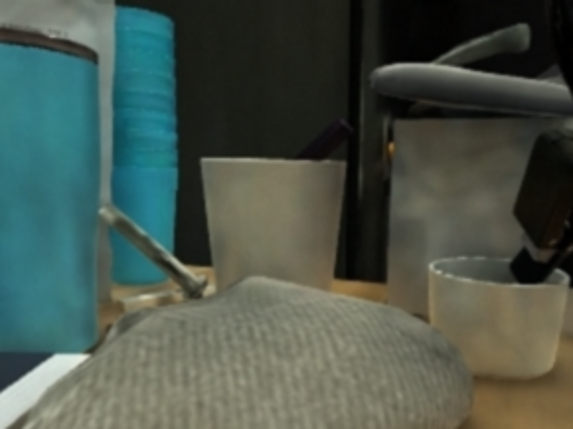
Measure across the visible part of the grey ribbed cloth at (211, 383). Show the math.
Actual span ~ 16.9 cm
Opposite edges: (31, 410), (458, 348)
Span in pixels = sqrt((458 - 31)**2 + (410 - 348)**2) = 431 px
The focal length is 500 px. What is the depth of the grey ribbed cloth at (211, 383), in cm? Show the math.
Depth = focal length * actual span / span in pixels = 500 * 16.9 / 431 = 19.6 cm
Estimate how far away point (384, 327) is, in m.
0.222
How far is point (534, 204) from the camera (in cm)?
24.5
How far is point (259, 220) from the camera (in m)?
0.313
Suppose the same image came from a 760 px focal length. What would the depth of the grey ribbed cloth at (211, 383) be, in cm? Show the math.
Depth = focal length * actual span / span in pixels = 760 * 16.9 / 431 = 29.8 cm
